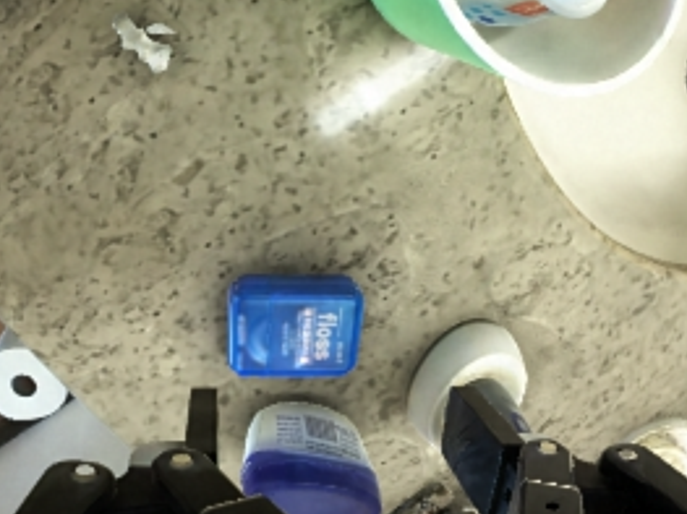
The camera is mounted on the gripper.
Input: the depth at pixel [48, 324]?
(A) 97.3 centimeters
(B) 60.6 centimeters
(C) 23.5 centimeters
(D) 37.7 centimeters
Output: (C)
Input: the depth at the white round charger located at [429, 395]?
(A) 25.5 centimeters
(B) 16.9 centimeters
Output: (A)
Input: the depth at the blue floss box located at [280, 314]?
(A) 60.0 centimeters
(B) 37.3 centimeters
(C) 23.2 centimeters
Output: (C)
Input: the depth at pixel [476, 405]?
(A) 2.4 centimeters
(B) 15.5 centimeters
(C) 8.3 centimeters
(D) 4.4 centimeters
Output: (B)
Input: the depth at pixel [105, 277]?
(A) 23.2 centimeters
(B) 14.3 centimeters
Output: (A)
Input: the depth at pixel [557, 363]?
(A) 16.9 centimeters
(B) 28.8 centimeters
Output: (B)
